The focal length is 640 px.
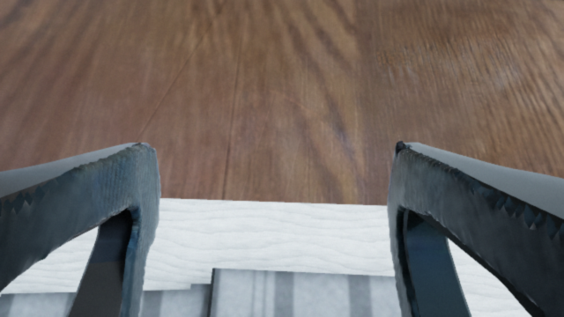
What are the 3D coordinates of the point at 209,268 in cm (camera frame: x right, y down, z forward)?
(-2.8, 4.2, 24.5)

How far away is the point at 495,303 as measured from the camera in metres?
0.24

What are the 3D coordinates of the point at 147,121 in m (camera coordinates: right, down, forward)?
(-0.088, -0.024, 0.420)

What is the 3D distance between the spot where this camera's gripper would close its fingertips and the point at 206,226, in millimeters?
148

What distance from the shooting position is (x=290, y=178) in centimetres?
39.3

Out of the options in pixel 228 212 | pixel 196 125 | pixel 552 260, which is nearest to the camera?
pixel 552 260

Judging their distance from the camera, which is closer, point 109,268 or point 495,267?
point 495,267

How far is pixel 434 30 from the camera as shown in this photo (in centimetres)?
50.3

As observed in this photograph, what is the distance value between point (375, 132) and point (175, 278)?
218mm

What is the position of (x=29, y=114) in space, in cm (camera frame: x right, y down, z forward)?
(-16.5, -2.9, 42.0)

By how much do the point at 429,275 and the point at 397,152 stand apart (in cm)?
2.1

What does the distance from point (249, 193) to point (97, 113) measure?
0.397ft

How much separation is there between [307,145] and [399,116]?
70 mm

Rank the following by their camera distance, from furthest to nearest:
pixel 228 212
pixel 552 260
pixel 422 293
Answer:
pixel 228 212 → pixel 422 293 → pixel 552 260

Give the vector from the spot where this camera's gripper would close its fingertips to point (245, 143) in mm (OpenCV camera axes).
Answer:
(-22, -13, 296)

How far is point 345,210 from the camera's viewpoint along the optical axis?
0.877ft

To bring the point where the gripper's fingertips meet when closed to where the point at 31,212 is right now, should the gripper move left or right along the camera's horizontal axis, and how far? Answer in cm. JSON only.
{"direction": "left", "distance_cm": 2.3}

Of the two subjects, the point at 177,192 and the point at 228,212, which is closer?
the point at 228,212

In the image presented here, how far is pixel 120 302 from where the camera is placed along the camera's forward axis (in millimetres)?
96

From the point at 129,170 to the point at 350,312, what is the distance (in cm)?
14.0

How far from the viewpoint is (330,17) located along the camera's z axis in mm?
508

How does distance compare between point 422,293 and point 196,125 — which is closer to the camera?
point 422,293

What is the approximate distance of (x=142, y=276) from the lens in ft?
0.34

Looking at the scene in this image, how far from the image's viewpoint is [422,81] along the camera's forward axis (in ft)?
1.51

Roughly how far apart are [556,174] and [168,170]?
24.3 centimetres

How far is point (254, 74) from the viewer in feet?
1.50

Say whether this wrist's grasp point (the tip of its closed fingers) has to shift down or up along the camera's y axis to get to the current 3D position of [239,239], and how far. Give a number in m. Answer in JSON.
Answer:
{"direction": "down", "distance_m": 0.029}
